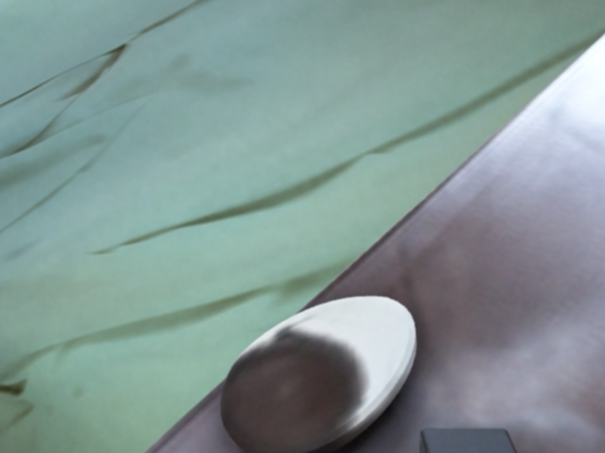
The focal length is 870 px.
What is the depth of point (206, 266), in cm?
29.8
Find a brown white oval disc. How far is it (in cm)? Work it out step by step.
Pixel: (322, 382)
Edge pixels: (230, 438), (411, 317)
Apparent span = sqrt((411 - 230)**2 + (438 - 317)**2) = 218 px
True span ~ 3.5 cm
Distance = focal length * true span / apparent span = 870 * 3.5 / 218 = 14.0 cm
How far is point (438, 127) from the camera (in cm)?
35.1
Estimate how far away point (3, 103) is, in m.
0.517
